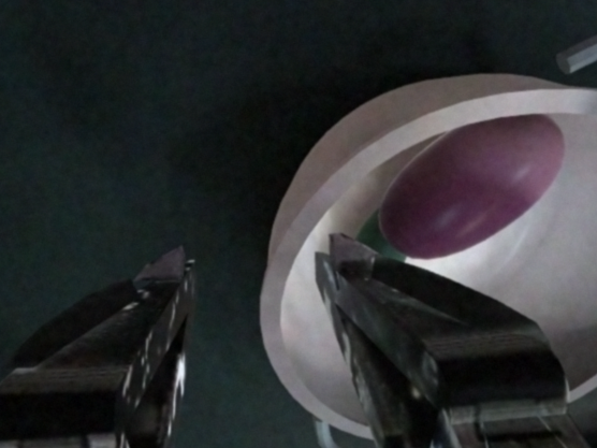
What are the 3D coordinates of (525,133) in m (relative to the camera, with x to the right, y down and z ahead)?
(0.062, -0.025, 0.141)

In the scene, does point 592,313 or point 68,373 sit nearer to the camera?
point 68,373

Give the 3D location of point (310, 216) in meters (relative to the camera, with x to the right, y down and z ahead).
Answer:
(0.003, -0.002, 0.117)

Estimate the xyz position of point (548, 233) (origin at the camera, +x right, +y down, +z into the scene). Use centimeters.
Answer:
(9.2, 0.4, 19.0)

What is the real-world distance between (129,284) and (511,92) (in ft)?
0.29

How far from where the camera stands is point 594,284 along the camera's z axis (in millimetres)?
176

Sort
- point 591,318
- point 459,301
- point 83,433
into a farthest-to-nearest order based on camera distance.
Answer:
point 591,318
point 459,301
point 83,433

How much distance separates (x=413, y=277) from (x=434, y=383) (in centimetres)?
2.5

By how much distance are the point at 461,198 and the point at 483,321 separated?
61 millimetres

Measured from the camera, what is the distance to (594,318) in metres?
0.17

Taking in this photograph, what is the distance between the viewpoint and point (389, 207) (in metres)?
0.16

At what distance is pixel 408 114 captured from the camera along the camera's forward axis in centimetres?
11.5

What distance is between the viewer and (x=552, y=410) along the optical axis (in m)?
0.08

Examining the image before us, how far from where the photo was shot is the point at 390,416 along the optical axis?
110mm

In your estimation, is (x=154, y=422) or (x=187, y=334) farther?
(x=187, y=334)

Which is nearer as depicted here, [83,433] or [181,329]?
[83,433]

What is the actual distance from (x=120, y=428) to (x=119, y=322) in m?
0.03

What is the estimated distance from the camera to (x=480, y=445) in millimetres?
74

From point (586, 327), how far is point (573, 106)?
95mm

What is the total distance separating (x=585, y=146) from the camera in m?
0.16

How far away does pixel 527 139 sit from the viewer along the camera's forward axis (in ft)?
0.46

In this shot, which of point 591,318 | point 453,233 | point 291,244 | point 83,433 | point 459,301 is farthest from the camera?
point 591,318

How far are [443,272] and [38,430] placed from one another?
162 mm
